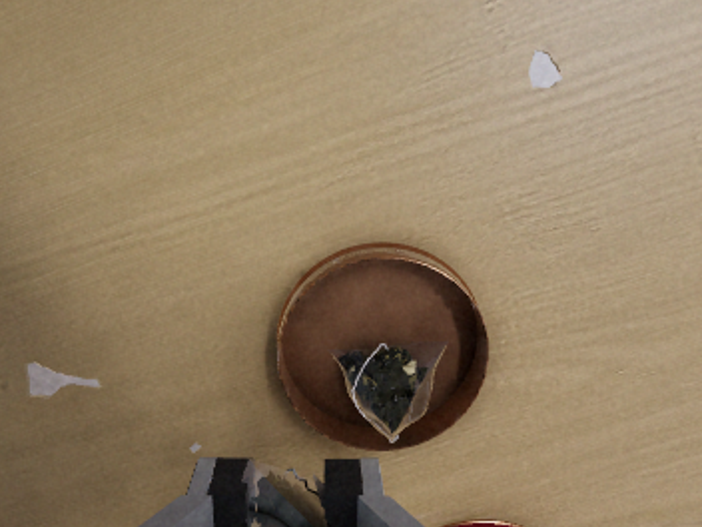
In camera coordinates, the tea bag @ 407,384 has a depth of 24.0 cm.
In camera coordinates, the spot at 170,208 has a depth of 24.3 cm.
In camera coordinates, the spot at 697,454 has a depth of 28.9 cm.
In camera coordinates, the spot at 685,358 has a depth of 27.4 cm.
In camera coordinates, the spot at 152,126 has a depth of 23.3 cm.
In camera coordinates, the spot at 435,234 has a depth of 25.2 cm.
